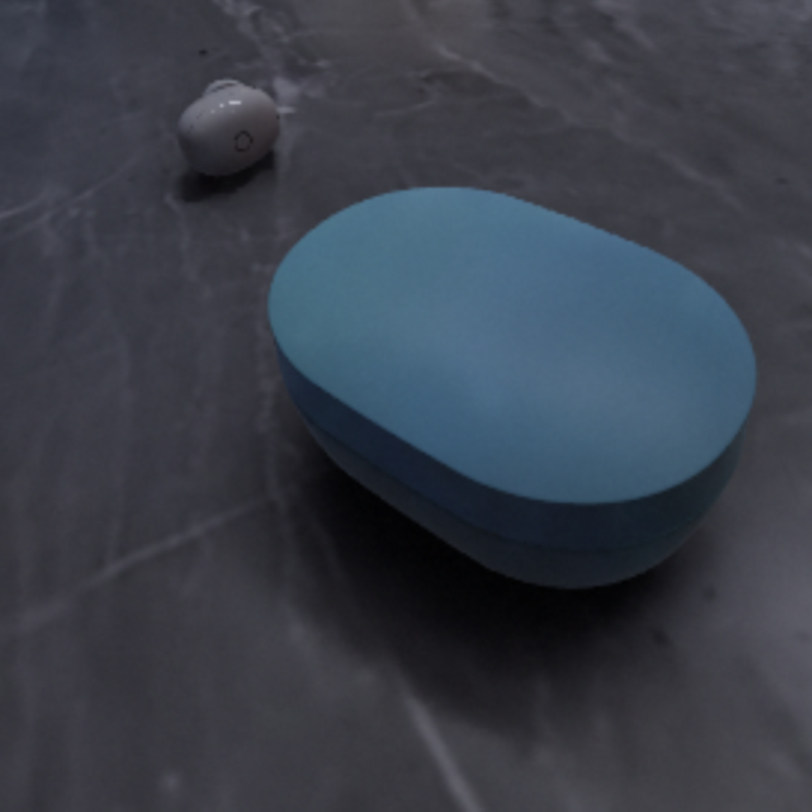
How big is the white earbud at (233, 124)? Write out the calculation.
Real span: about 2.1 cm
Opposite edges: (192, 166), (266, 92)
Apparent span = sqrt((266 - 192)^2 + (166 - 92)^2) = 105 px
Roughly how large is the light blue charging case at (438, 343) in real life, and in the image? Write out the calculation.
Real span: about 5.7 cm
Opposite edges: (279, 264), (725, 486)
Apparent span = sqrt((725 - 279)^2 + (486 - 264)^2) = 498 px
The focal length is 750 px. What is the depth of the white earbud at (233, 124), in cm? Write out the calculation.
Depth = focal length * real span / apparent span = 750 * 2.1 / 105 = 15.0 cm
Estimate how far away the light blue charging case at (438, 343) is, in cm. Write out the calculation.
Depth = focal length * real span / apparent span = 750 * 5.7 / 498 = 8.6 cm
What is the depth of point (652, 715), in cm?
7.9
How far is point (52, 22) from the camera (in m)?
0.221
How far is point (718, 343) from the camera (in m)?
0.080
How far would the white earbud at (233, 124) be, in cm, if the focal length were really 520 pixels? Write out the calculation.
Depth = focal length * real span / apparent span = 520 * 2.1 / 105 = 10.4 cm
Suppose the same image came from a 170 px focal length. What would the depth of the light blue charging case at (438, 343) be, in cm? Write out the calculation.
Depth = focal length * real span / apparent span = 170 * 5.7 / 498 = 1.9 cm
